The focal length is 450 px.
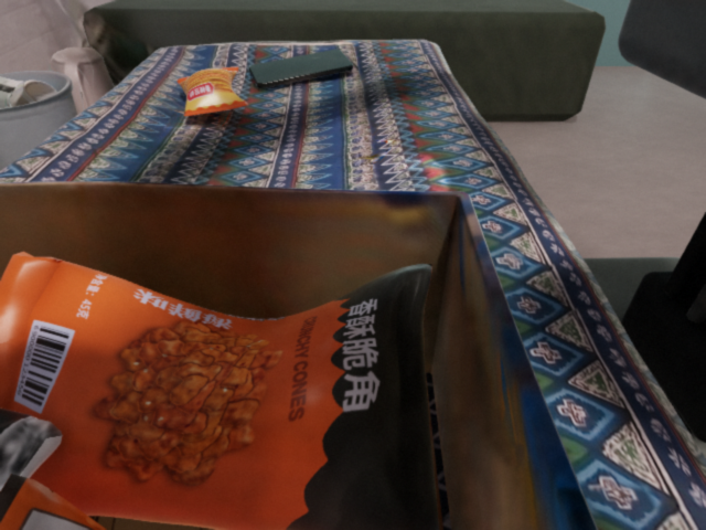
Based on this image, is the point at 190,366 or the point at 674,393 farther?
the point at 674,393

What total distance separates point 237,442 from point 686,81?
0.324 metres

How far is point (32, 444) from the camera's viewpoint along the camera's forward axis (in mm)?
127

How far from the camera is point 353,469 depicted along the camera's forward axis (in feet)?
0.444

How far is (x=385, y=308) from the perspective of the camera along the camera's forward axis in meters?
0.155

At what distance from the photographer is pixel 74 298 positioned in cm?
16.6

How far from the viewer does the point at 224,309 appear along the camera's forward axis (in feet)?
0.753

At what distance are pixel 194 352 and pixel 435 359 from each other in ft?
0.449

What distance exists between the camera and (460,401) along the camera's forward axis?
0.179 meters

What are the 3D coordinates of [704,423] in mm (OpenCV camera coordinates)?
(319, 144, 407)

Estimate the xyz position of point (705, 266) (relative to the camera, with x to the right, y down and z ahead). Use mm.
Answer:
(331, 2, 421)

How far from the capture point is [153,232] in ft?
0.666

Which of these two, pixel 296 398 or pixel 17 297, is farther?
pixel 17 297

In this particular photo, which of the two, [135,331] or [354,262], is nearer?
[135,331]

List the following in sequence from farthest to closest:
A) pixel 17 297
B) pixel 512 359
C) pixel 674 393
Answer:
1. pixel 674 393
2. pixel 17 297
3. pixel 512 359

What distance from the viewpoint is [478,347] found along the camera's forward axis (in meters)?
0.152

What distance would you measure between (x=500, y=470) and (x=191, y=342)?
10.6 cm

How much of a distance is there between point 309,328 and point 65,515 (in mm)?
78

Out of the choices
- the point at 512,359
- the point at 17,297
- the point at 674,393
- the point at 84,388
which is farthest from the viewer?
the point at 674,393

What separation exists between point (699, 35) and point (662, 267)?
1.488ft

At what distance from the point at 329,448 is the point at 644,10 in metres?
0.356

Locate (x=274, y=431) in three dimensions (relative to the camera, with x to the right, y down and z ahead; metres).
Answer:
(-0.022, 0.046, 0.125)

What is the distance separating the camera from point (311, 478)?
5.08 inches
